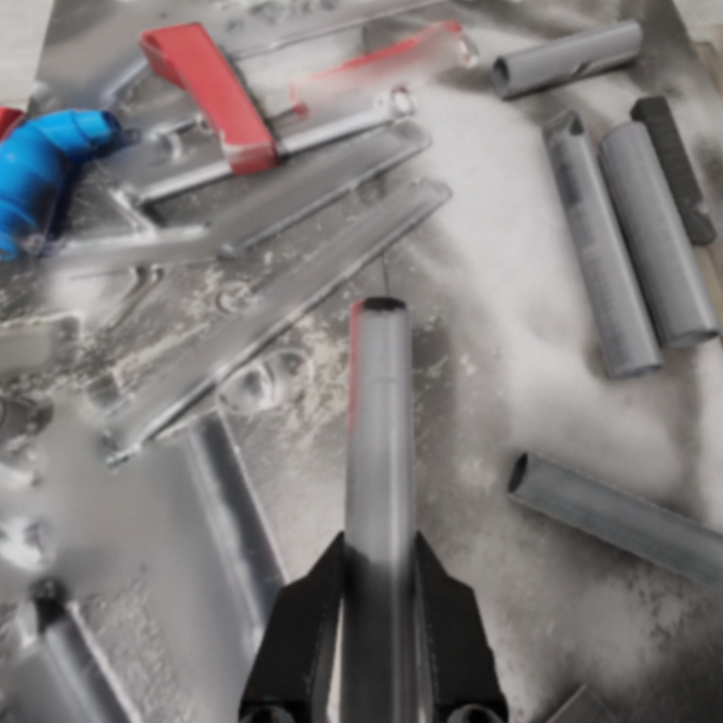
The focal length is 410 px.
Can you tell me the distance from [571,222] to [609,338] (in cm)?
6.7

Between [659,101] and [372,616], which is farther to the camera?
[659,101]

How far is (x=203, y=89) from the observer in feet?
0.81

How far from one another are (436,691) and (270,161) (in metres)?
0.26

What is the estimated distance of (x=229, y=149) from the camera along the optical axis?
0.23m

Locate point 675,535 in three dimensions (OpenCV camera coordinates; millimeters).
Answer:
(124, 68, 151)

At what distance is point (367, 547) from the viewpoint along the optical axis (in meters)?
0.11

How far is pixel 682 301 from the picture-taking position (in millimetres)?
181

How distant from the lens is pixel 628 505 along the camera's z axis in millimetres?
156

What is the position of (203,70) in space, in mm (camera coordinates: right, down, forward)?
(-92, -174, 252)

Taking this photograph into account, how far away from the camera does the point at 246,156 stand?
0.24 meters

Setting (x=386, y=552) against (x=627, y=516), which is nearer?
(x=386, y=552)

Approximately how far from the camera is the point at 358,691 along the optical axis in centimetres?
10.3

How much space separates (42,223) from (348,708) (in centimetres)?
26.7

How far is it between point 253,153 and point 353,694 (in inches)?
9.81

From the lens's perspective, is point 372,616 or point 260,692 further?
point 372,616

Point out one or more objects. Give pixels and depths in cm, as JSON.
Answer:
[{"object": "short gray pipe", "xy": [625, 35], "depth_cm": 24.0}, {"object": "red angular handle", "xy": [244, 134], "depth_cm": 23.4}, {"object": "blue pipe fitting", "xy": [0, 179], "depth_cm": 22.3}]

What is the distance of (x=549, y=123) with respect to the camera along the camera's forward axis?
8.91 inches
